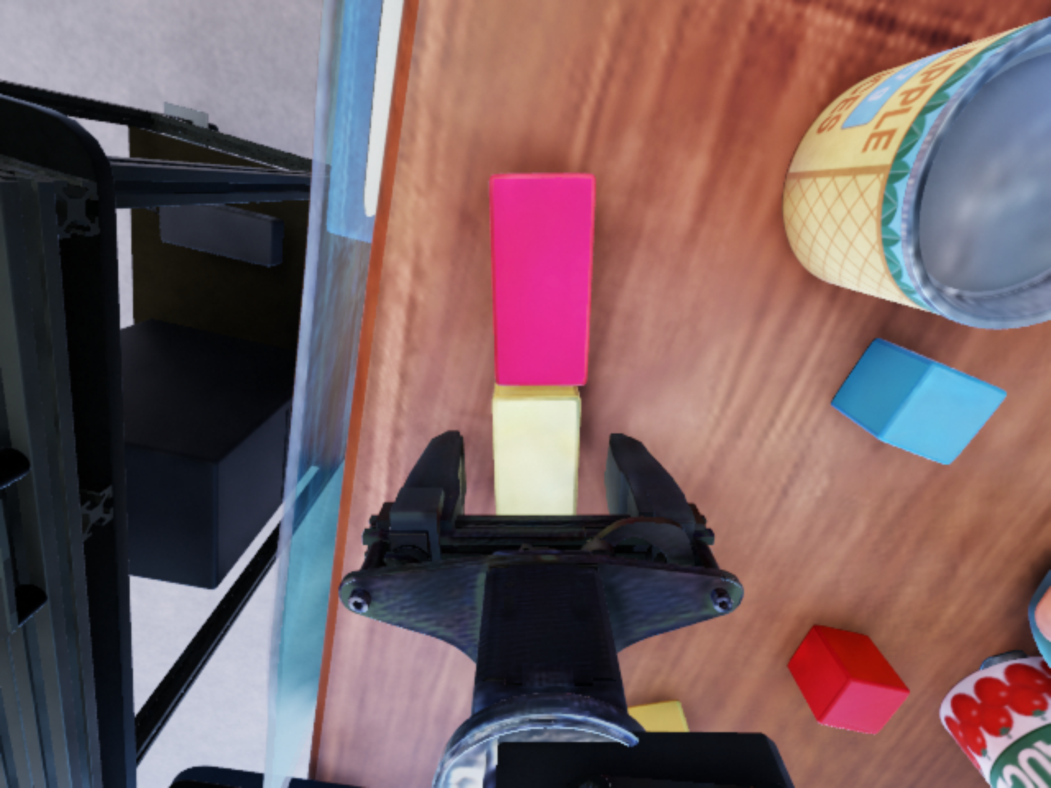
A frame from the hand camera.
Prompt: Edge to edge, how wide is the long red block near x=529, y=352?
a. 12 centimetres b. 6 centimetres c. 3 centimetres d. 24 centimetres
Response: c

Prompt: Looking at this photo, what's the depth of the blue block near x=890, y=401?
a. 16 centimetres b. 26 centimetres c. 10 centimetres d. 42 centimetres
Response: a

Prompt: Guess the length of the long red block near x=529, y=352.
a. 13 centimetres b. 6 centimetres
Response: b

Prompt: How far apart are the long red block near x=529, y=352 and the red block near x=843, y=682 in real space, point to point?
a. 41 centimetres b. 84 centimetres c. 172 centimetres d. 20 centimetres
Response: d

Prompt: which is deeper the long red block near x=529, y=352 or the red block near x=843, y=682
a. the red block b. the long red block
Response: a

